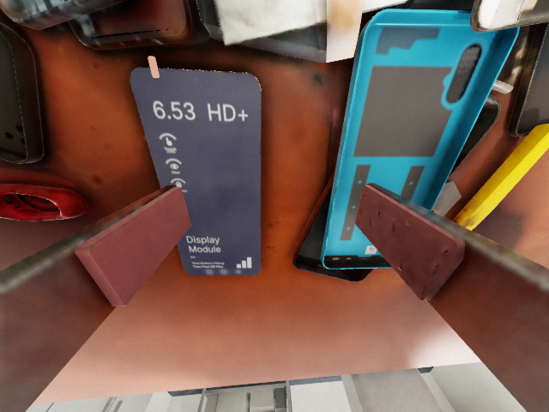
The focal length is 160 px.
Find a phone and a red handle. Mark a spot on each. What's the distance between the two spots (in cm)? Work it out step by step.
Phone: at (177, 110), depth ~ 9.8 cm
Red handle: at (66, 204), depth ~ 11.5 cm
Difference across the image ~ 10.7 cm
Depth difference = 11.5 - 9.8 = 1.7 cm
Distance = sqrt(difference across the image**2 + depth difference**2) = sqrt(10.7**2 + 1.7**2) = 10.8 cm
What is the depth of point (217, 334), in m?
0.223
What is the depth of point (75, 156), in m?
0.115
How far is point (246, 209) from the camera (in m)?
0.130
